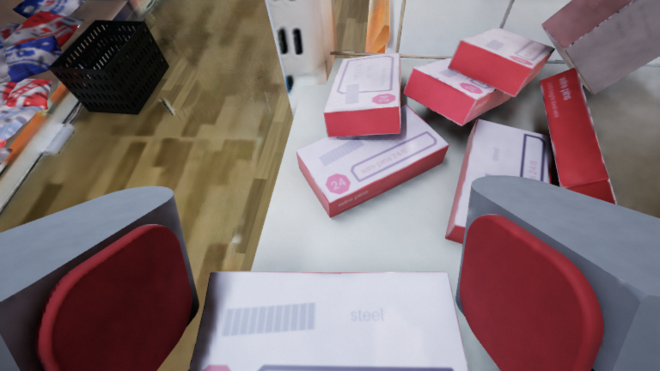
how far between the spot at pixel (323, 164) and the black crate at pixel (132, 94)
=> 177.5 cm.
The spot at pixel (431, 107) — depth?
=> 15.3 cm.
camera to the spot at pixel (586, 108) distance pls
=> 12.9 cm.
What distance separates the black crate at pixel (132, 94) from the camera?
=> 155.3 cm.
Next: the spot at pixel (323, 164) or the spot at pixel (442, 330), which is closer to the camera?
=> The spot at pixel (442, 330).
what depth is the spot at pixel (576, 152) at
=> 12.2 cm.
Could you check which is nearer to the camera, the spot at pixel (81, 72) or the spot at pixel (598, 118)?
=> The spot at pixel (598, 118).
